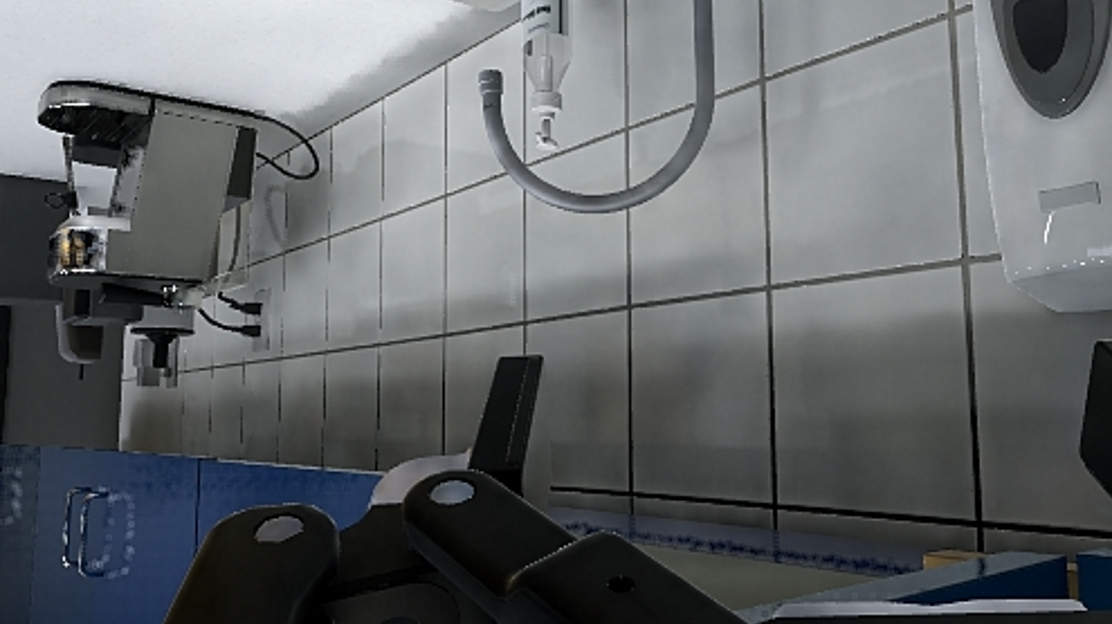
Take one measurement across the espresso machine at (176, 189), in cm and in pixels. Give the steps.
Actual size ≈ 30.1 cm
Edge pixels: (171, 284), (181, 99)
Apparent size = √((181 − 171)² + (284 − 99)²) = 185 px
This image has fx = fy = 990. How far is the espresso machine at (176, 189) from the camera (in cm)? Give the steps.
Depth = focal length × actual size ÷ apparent size = 990 × 30.1 ÷ 185 = 161.1 cm
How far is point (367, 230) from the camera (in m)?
1.615
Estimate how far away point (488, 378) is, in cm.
129.6
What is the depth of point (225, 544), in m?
0.104
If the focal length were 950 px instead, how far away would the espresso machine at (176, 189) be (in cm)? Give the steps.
Depth = focal length × actual size ÷ apparent size = 950 × 30.1 ÷ 185 = 154.6 cm
